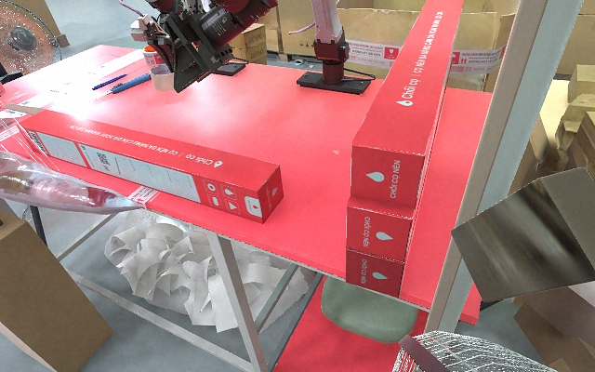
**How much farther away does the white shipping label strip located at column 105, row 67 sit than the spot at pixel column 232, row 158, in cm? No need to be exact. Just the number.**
66

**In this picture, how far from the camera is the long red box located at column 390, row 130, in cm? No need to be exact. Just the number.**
42

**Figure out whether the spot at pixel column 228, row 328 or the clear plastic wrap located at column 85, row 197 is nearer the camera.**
clear plastic wrap located at column 85, row 197

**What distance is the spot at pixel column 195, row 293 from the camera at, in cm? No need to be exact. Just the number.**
140

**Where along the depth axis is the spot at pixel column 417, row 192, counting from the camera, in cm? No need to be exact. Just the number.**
41

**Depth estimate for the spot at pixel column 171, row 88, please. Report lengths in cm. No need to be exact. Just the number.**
102

